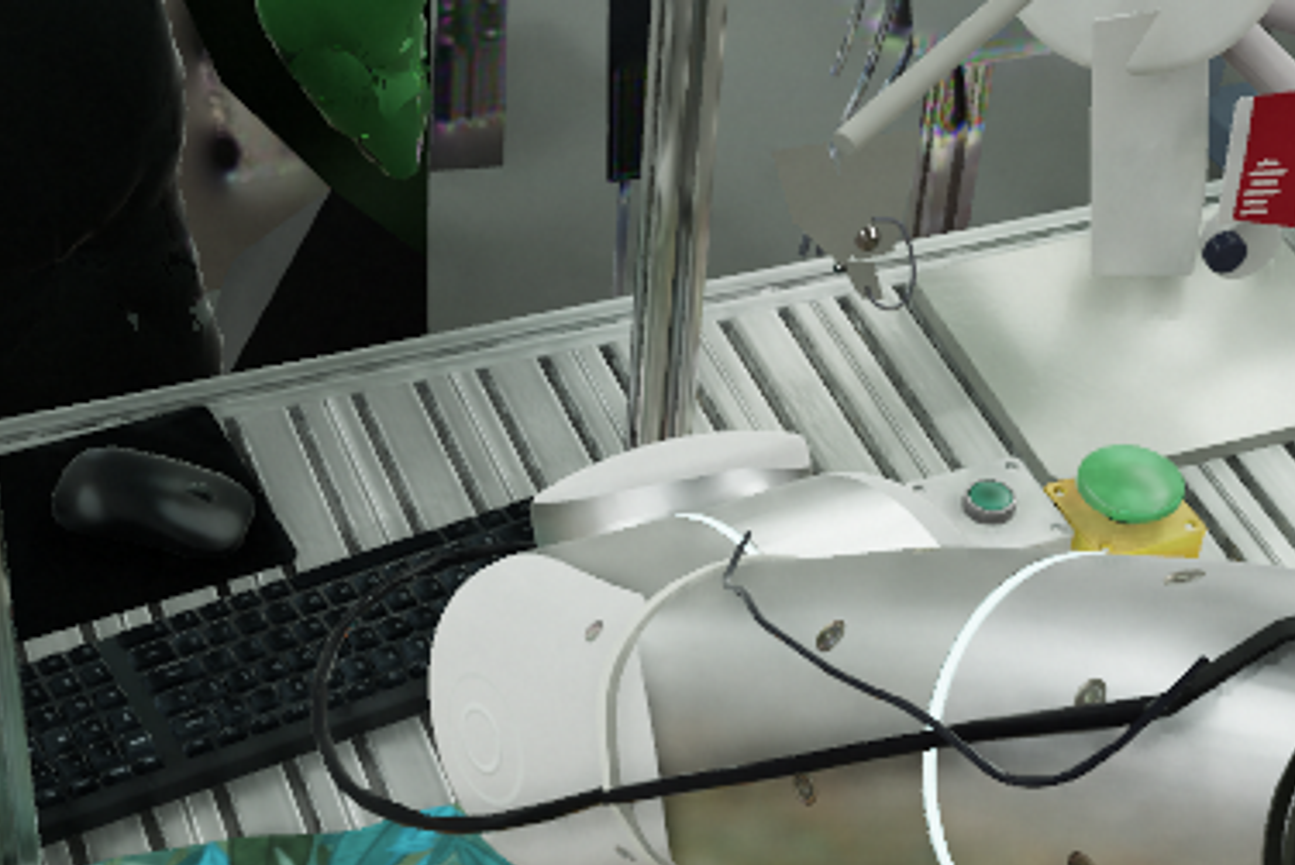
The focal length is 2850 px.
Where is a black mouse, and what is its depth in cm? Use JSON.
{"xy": [167, 487], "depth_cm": 162.1}
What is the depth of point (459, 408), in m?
1.73
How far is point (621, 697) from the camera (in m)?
0.78
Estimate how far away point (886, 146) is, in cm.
154.6
